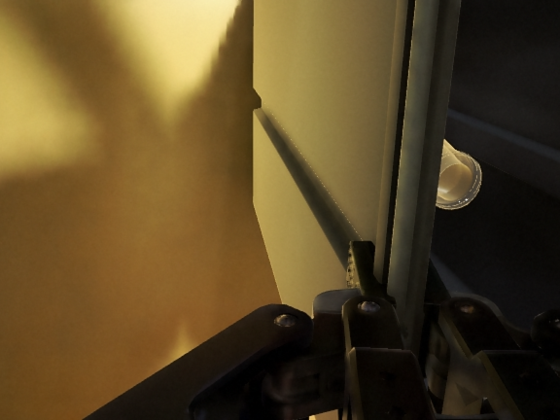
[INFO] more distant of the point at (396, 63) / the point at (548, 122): The point at (548, 122)
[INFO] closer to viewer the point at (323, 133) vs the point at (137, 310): The point at (323, 133)
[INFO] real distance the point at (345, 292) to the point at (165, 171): 38.3 cm
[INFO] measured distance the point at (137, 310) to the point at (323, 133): 37.2 cm
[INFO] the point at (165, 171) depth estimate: 50.3 cm
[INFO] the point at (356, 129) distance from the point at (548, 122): 15.7 cm
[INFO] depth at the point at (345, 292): 14.2 cm
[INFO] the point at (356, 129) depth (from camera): 17.6 cm
